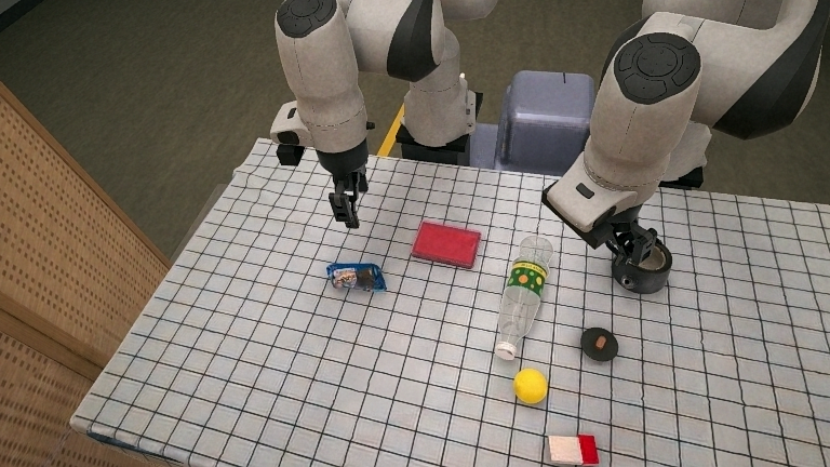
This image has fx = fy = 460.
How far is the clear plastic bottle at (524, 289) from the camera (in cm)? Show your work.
Real span ~ 6.0 cm
Edges: (507, 284), (541, 295)
Apparent span = sqrt((541 - 507)**2 + (295 - 284)**2) = 36 px
Distance from the camera = focal length * real span / apparent span = 460 * 6.0 / 36 = 76.7 cm
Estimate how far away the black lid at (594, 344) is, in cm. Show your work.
Real span ~ 6.0 cm
Edges: (580, 344), (617, 344)
Apparent span = 617 - 580 = 37 px
Distance from the camera = focal length * real span / apparent span = 460 * 6.0 / 37 = 74.6 cm
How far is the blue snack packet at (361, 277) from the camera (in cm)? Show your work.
Real span ~ 10.1 cm
Edges: (329, 277), (383, 277)
Apparent span = 383 - 329 = 54 px
Distance from the camera = focal length * real span / apparent span = 460 * 10.1 / 54 = 86.0 cm
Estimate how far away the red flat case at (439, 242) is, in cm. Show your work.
Real span ~ 12.4 cm
Edges: (416, 237), (477, 250)
Apparent span = sqrt((477 - 416)**2 + (250 - 237)**2) = 62 px
Distance from the camera = focal length * real span / apparent span = 460 * 12.4 / 62 = 92.0 cm
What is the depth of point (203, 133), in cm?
235.9
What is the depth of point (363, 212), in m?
0.982
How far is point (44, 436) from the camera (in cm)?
89.8
